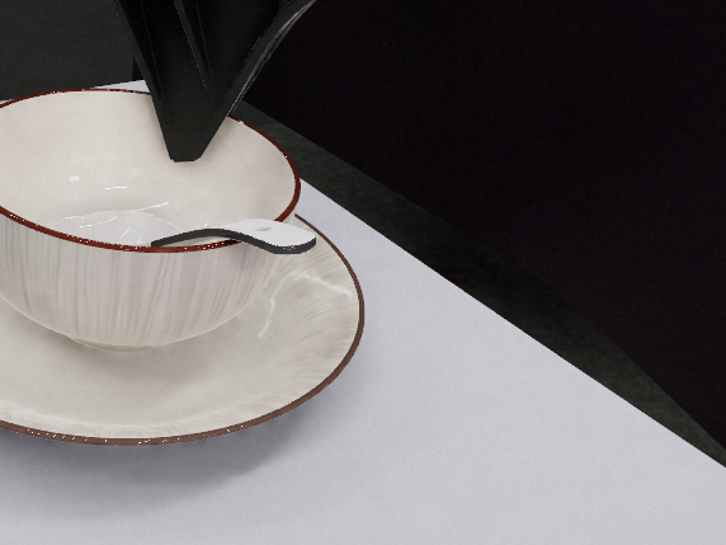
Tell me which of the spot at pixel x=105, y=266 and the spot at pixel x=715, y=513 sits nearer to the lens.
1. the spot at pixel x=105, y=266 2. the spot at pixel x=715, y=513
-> 1
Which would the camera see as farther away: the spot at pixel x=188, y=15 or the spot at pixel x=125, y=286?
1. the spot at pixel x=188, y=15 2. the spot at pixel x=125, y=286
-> 1
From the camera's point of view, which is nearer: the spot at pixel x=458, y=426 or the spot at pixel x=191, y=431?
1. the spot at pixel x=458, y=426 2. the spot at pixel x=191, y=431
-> 2
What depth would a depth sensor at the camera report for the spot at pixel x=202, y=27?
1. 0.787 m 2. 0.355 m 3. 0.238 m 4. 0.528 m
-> 2
